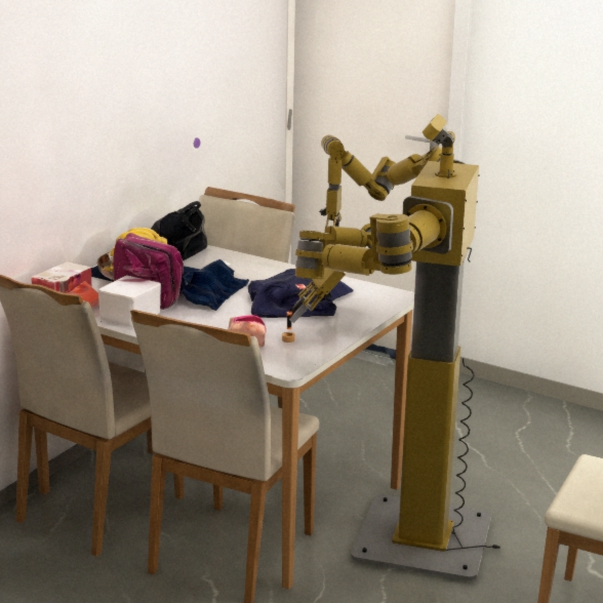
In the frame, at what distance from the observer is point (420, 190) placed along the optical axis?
375.8 centimetres

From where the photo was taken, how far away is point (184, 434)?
3.95 meters

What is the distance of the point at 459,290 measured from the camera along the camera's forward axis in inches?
157.60

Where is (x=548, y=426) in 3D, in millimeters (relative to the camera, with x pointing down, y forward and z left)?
(538, 5215, -1065)

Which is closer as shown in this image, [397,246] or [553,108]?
[397,246]

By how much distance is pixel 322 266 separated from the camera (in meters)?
3.78

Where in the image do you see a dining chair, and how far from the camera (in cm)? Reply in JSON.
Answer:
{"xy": [198, 416], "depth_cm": 389.8}

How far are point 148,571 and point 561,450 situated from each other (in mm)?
1852

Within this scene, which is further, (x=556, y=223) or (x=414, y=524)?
(x=556, y=223)

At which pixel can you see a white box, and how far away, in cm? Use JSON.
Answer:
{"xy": [137, 288], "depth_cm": 412.7}

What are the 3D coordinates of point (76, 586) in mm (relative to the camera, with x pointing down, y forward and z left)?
(962, 4071, 761)

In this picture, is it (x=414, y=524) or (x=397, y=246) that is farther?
(x=414, y=524)

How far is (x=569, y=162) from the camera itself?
5.09 metres

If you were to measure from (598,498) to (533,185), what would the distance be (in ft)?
6.07

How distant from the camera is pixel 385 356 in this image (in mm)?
5837

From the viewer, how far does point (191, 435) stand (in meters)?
3.94

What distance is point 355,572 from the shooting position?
13.703 ft

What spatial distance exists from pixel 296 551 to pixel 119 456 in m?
0.97

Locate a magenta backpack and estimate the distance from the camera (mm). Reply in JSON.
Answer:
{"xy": [150, 255], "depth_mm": 4195}

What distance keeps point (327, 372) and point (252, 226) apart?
108.0cm
